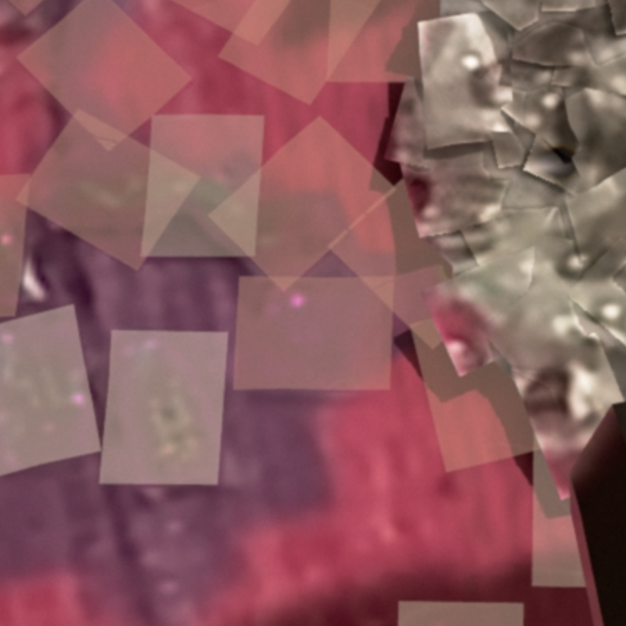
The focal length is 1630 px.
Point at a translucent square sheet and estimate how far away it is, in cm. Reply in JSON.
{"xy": [215, 201], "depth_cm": 29.7}
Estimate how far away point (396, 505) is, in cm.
28.0
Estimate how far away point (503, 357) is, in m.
0.285
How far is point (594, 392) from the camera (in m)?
0.272
